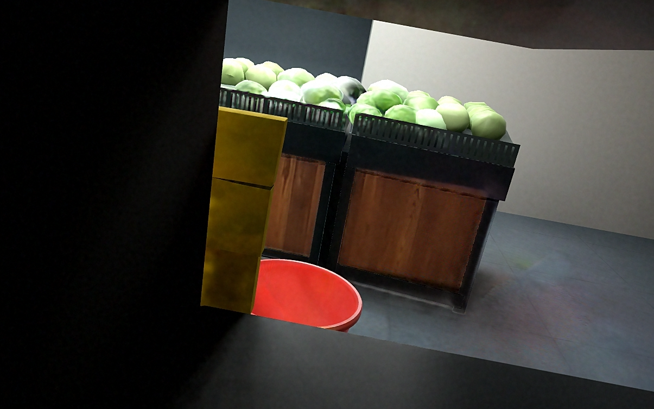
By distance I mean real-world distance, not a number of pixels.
> I'm wondering how far point (454, 275) is from point (455, 124).
0.727 m
> I'm wondering how far point (196, 100) is from point (277, 325).
0.273 m
> I'm wondering how far point (86, 176) is from point (140, 175).
0.074 m
> What is the depth value of point (454, 275)?
2.319 m
> does point (140, 175) sit closer to the lens than point (455, 124) does
yes
> For my depth test, please say which of point (86, 176) and point (196, 100) is the farther object.
point (196, 100)
> Guess how far point (309, 234) is from the lens.
2.408 m
